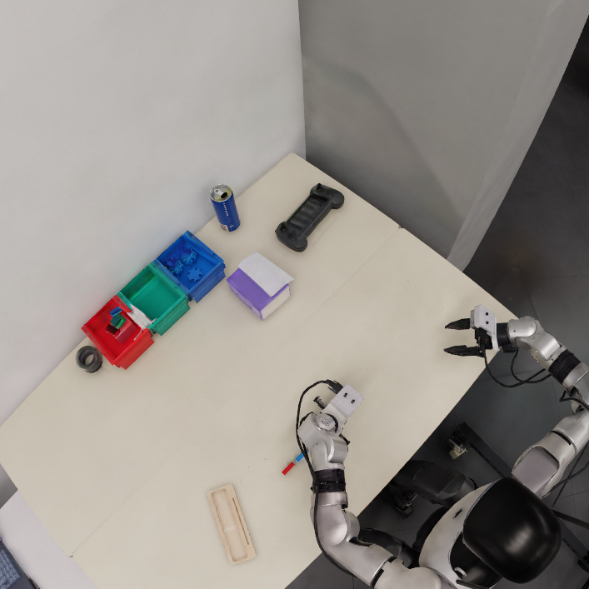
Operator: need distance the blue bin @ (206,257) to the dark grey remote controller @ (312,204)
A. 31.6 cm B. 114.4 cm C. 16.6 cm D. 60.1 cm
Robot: A
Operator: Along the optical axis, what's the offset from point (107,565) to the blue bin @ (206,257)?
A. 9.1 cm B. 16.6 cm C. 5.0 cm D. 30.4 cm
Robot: D
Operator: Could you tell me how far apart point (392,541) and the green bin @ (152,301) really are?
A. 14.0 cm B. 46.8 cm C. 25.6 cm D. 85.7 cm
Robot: D
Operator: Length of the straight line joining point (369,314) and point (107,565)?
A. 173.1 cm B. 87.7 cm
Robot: B
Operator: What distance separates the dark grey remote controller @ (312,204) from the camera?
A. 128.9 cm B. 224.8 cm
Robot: A
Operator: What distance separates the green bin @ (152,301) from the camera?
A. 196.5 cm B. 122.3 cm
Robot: B
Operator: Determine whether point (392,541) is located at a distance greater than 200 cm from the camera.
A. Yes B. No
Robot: B
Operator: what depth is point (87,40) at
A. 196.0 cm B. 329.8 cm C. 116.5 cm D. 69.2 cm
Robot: D
